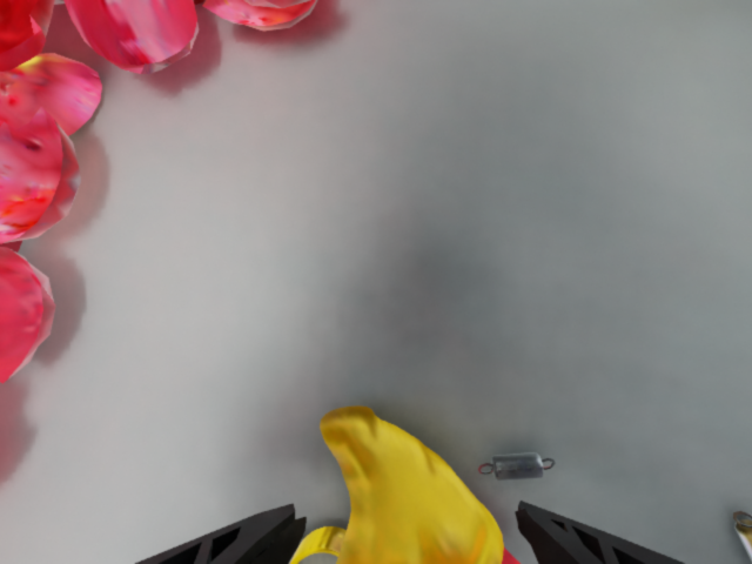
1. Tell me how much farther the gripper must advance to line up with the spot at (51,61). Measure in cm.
0.8
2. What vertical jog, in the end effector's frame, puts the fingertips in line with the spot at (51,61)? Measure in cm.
up: 15.5
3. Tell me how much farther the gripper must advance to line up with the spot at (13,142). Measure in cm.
0.9
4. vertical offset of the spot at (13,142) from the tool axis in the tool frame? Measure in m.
up: 0.123
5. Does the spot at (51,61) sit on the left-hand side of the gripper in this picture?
Yes.
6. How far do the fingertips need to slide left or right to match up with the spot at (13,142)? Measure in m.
left: 0.146
